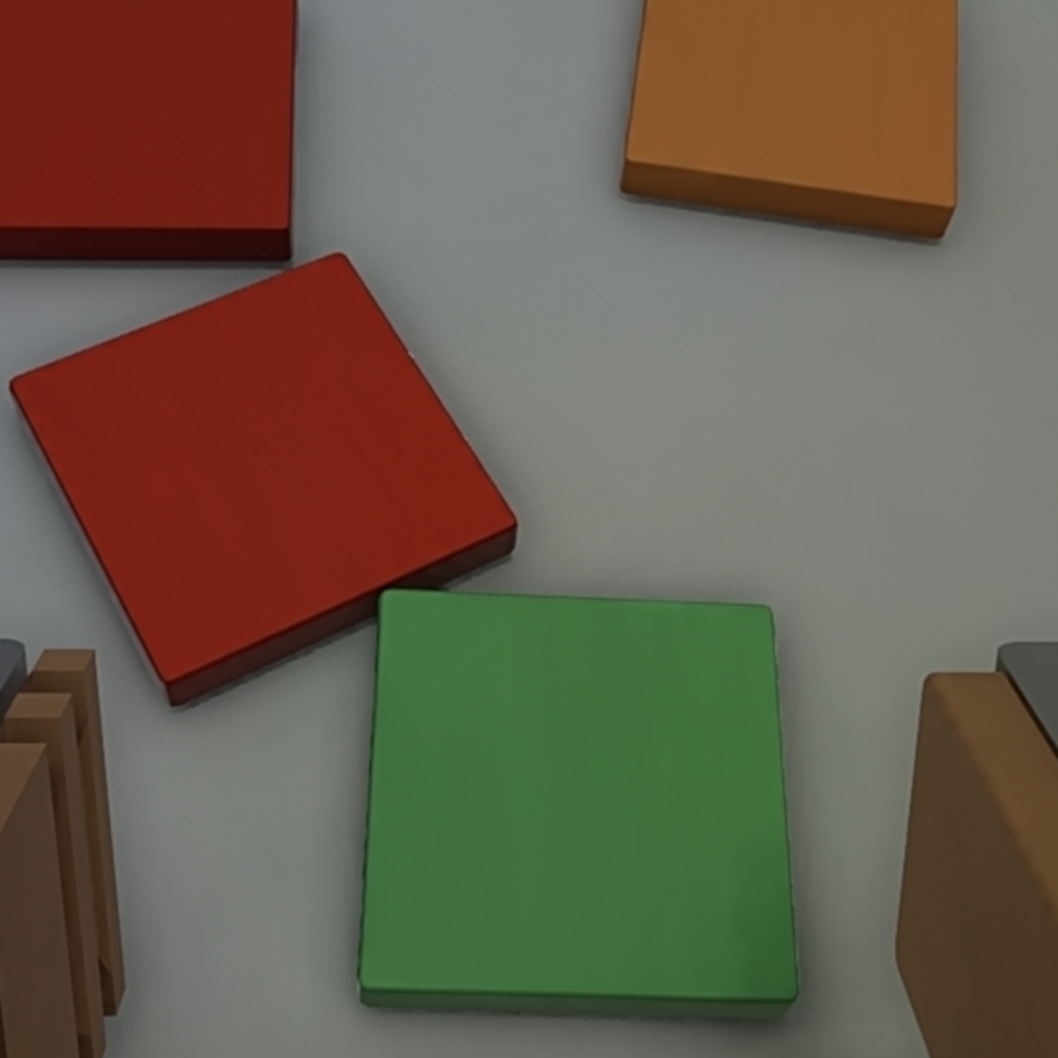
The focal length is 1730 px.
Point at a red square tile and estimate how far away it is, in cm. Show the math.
Position in the image: (268, 409)
Edges: (85, 546), (431, 387)
Size in the image = sqrt((431 - 85)^2 + (546 - 387)^2) = 381 px
True size ≈ 2.5 cm
Depth = focal length * true size / size in the image = 1730 * 2.5 / 381 = 11.4 cm
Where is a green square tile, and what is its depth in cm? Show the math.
Position in the image: (523, 800)
Edges: (368, 798), (787, 809)
Size in the image = sqrt((787 - 368)^2 + (809 - 798)^2) = 419 px
True size ≈ 2.5 cm
Depth = focal length * true size / size in the image = 1730 * 2.5 / 419 = 10.3 cm
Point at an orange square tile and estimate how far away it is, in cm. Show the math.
Position in the image: (751, 117)
Edges: (635, 60), (957, 107)
Size in the image = sqrt((957 - 635)^2 + (107 - 60)^2) = 325 px
True size ≈ 2.5 cm
Depth = focal length * true size / size in the image = 1730 * 2.5 / 325 = 13.3 cm
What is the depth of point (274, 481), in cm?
11.1
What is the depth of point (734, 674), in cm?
10.6
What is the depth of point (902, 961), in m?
0.07
